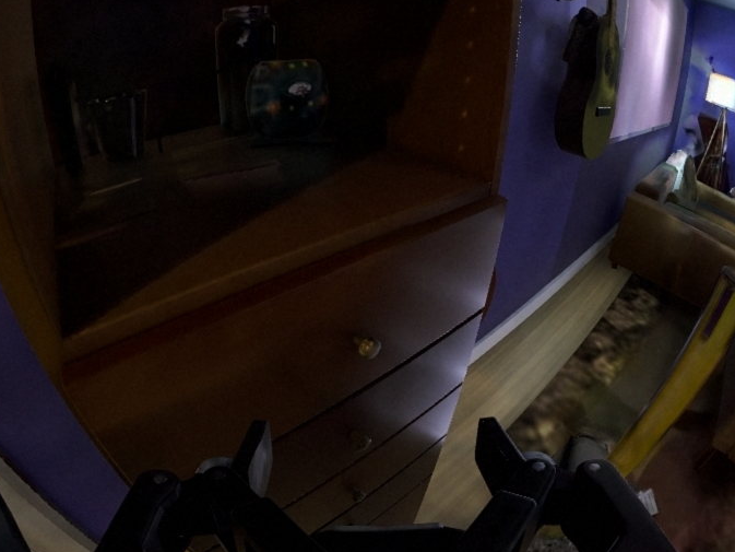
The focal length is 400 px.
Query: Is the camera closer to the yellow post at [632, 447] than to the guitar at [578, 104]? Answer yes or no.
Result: yes
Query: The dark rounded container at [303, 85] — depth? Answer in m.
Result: Estimated at 0.399 m.
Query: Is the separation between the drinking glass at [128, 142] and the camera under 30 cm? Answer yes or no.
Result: no
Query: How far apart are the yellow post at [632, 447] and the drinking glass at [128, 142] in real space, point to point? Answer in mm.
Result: Around 921 mm.
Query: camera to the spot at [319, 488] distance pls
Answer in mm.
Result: Somewhere near 353 mm.
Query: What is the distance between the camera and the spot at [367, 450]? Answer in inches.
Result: The spot at [367, 450] sits about 15.0 in away.
